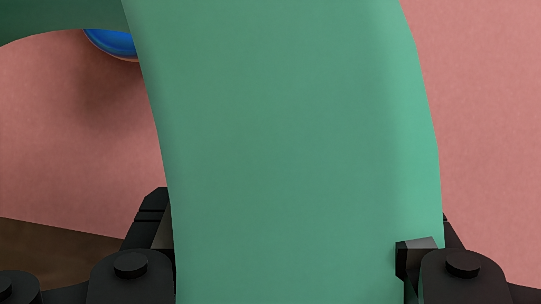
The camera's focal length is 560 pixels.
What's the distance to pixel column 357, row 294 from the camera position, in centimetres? Around 9.2 centimetres
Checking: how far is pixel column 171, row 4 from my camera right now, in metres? Around 0.086 metres
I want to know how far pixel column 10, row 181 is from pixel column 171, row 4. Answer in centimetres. Around 27.1 centimetres
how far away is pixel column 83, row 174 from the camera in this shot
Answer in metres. Around 0.317 metres
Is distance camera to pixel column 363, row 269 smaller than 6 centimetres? No
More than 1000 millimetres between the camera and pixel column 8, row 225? No
